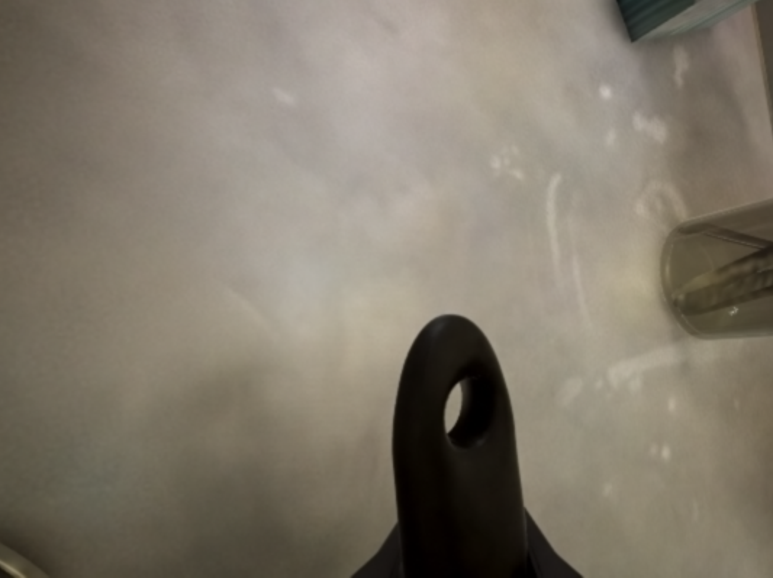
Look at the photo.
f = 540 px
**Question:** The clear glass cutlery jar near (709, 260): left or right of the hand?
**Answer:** right

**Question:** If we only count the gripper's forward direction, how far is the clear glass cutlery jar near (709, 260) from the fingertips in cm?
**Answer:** ~13.9 centimetres

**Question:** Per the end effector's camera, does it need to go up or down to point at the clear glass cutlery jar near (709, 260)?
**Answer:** up

